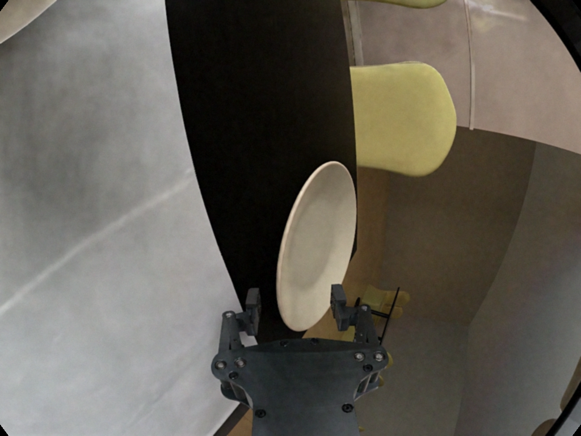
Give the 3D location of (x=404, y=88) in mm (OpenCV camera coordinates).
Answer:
(399, -454, 714)

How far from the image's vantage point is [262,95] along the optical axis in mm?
158

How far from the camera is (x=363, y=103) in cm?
78.9

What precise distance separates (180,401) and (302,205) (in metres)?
0.181

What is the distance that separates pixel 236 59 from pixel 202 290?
0.145 metres

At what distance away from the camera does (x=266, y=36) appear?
0.146m

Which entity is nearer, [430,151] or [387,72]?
[387,72]

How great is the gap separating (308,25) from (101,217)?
9.27 inches

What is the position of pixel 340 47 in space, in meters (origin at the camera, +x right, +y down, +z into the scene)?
(0.062, -0.213, 0.251)

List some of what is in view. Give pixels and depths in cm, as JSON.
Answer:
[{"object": "plate", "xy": [321, 199], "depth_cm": 25.0}]

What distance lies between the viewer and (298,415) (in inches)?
3.13

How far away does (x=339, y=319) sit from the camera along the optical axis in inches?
5.74

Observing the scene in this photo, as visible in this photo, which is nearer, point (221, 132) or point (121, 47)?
point (121, 47)

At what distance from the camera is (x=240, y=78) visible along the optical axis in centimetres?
13.7

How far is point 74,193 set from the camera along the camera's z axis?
70 millimetres

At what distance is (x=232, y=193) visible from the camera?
15.2cm

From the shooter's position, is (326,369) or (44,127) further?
(326,369)

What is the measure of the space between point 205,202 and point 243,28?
0.387 ft
